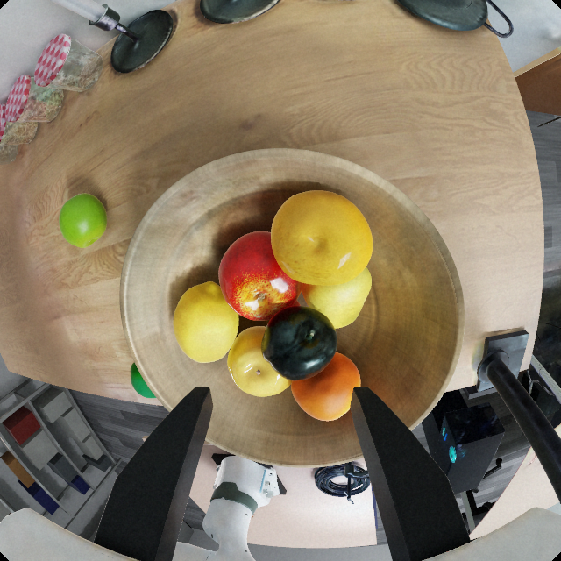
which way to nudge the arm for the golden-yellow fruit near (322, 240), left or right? Right
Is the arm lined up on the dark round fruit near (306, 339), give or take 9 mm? Nope
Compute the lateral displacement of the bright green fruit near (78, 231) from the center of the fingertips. 267 mm to the left
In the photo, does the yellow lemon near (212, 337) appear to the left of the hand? Yep
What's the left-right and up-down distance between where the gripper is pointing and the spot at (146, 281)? 132 mm to the left / 36 mm up
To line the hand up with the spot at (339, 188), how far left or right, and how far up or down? 43 mm to the right / 118 mm up
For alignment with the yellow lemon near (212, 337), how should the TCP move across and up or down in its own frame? 64 mm to the left / 12 mm down
